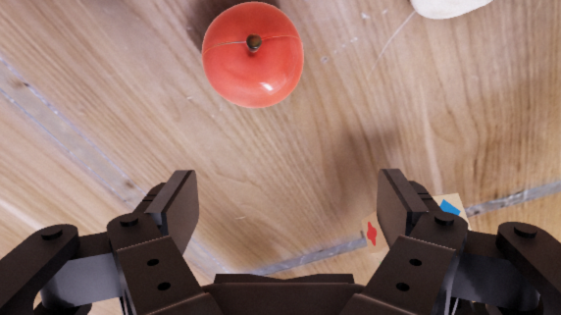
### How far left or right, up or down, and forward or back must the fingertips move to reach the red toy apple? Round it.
left by 1 cm, up by 4 cm, forward by 7 cm

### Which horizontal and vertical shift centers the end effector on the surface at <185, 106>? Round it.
left by 7 cm, up by 0 cm

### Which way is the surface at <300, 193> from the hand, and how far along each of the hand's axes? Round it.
right by 1 cm, down by 9 cm, forward by 18 cm

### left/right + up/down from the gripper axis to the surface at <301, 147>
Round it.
right by 1 cm, down by 4 cm

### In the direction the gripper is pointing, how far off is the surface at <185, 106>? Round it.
13 cm

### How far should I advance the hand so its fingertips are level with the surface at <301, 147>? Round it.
16 cm

